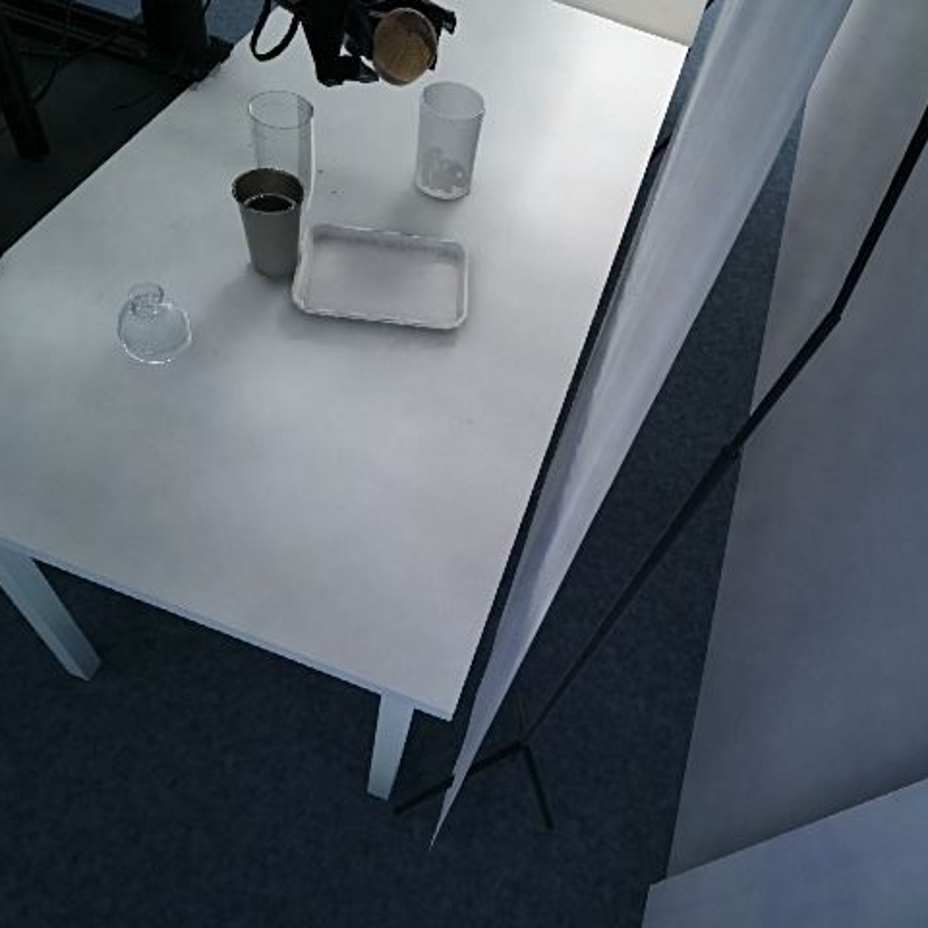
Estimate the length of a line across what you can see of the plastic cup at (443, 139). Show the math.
True size: about 9.0 cm
Edges: (417, 137), (477, 142)
Apparent size = sqrt((477 - 417)^2 + (142 - 137)^2) = 60 px
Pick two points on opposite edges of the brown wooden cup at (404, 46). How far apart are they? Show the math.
True size: about 7.6 cm
Edges: (373, 45), (436, 49)
Apparent size = sqrt((436 - 373)^2 + (49 - 45)^2) = 63 px
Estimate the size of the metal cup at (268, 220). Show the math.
True size: about 14.1 cm
Edges: (268, 168), (268, 277)
Apparent size = 277 - 168 = 109 px
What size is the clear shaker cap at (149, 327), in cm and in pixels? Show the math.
True size: about 8.7 cm
Edges: (126, 351), (176, 301)
Apparent size = sqrt((176 - 126)^2 + (351 - 301)^2) = 71 px
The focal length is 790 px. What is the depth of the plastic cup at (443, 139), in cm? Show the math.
Depth = focal length * true size / apparent size = 790 * 9.0 / 60 = 118.5 cm
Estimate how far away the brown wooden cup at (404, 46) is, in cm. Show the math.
Depth = focal length * true size / apparent size = 790 * 7.6 / 63 = 95.3 cm
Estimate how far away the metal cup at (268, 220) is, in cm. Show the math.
Depth = focal length * true size / apparent size = 790 * 14.1 / 109 = 102.2 cm
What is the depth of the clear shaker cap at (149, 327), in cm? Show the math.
Depth = focal length * true size / apparent size = 790 * 8.7 / 71 = 96.8 cm
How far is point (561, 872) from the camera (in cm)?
139.8
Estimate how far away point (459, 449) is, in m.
0.979
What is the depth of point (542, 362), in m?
1.086
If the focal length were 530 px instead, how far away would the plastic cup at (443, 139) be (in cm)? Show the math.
Depth = focal length * true size / apparent size = 530 * 9.0 / 60 = 79.5 cm
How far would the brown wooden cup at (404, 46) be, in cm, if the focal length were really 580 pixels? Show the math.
Depth = focal length * true size / apparent size = 580 * 7.6 / 63 = 70.0 cm
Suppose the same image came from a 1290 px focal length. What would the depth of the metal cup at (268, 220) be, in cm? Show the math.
Depth = focal length * true size / apparent size = 1290 * 14.1 / 109 = 166.9 cm
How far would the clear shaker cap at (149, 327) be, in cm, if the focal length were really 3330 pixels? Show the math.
Depth = focal length * true size / apparent size = 3330 * 8.7 / 71 = 408.0 cm
